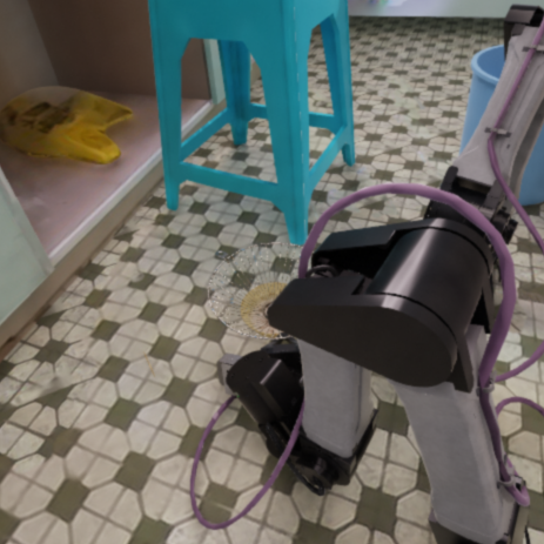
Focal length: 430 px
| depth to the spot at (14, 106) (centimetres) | 110.0 |
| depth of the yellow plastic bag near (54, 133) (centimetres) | 100.3 |
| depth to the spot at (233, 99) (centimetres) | 109.8 |
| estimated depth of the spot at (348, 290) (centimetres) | 26.7 |
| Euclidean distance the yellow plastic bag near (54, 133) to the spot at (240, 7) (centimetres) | 58.8 |
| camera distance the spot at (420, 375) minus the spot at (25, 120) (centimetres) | -78.7 |
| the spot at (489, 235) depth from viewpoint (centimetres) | 24.6 |
